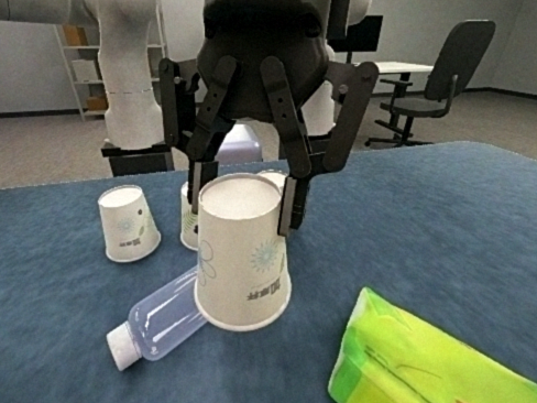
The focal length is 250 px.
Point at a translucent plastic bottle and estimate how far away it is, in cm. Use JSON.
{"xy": [182, 314], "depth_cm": 23.5}
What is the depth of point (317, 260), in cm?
34.7
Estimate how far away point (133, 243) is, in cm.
34.0
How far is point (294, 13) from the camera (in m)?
0.128
